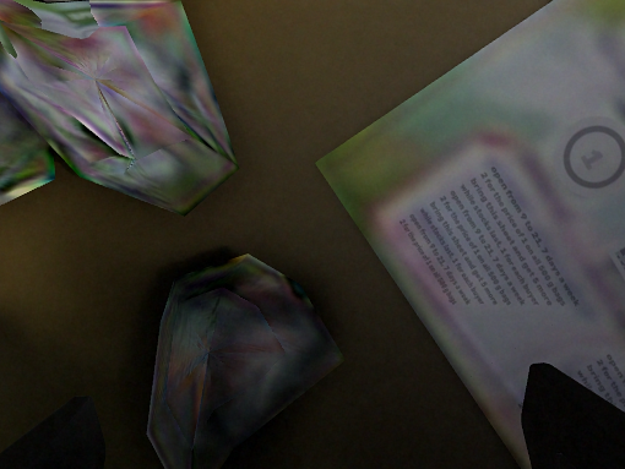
The estimated depth of the crumpled paper located at column 232, row 344 from the camera is 15.4 centimeters.
The estimated depth of pixel column 624, row 454 from the camera is 7.8 centimeters.
The estimated depth of pixel column 158, row 169 from the camera is 15.2 centimeters.
The estimated depth of pixel column 532, row 233 from the camera is 16.5 centimeters.
